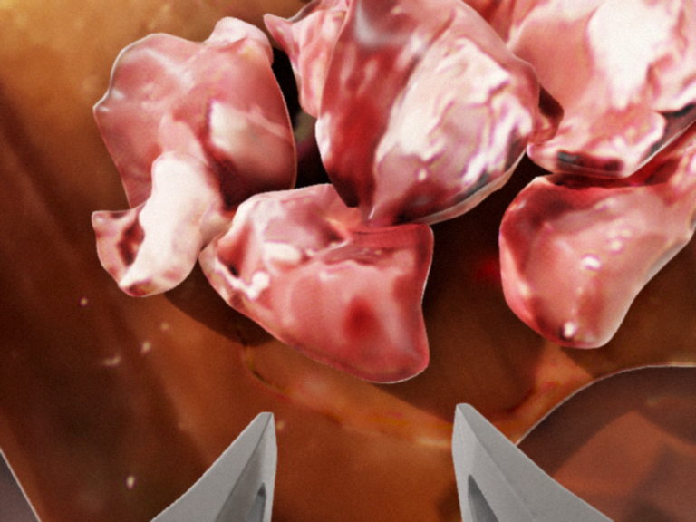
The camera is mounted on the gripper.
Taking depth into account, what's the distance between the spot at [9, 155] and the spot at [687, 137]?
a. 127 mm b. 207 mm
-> b.
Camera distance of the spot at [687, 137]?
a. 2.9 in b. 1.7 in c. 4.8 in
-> c.
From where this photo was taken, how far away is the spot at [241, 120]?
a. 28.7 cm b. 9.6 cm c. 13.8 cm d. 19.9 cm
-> c.
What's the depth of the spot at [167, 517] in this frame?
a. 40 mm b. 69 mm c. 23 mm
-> b.
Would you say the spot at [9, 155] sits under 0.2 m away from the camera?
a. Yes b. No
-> a.
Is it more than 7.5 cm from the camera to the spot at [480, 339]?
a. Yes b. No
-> a.
